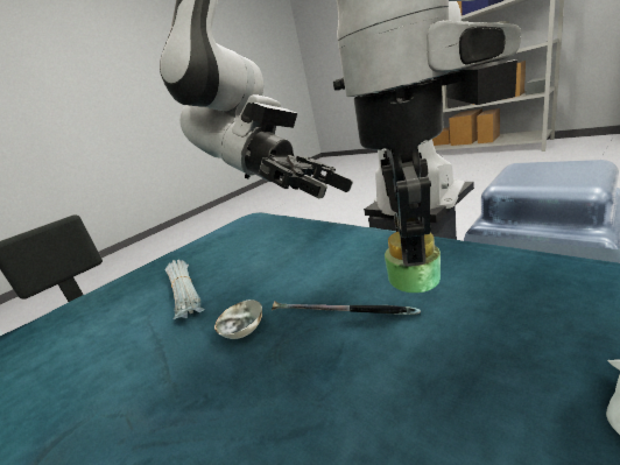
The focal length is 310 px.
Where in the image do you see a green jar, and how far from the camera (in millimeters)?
(413,281), 345 millimeters

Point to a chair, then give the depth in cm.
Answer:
[63,252], 99.9 cm

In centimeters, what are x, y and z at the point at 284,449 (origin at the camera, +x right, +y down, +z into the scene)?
(-2.4, 20.0, 28.8)

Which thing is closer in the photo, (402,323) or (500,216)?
(402,323)

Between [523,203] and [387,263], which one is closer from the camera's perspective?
[387,263]

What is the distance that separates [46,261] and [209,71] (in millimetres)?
957

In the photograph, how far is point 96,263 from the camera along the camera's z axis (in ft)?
3.530

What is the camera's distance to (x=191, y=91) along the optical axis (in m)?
0.444

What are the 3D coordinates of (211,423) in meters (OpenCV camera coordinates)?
(-0.106, 0.203, 0.326)

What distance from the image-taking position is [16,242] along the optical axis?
90.7 cm

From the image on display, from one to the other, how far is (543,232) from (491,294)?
291 mm

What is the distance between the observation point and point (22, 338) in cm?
56.6

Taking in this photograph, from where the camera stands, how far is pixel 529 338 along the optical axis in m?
0.352

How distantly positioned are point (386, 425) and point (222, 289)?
1.243ft

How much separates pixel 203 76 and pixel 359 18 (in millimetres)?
277

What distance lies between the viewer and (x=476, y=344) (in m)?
0.358

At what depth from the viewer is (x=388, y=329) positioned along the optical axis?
0.404 meters

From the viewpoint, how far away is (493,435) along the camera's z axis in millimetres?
271

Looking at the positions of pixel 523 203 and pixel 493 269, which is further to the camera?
pixel 523 203
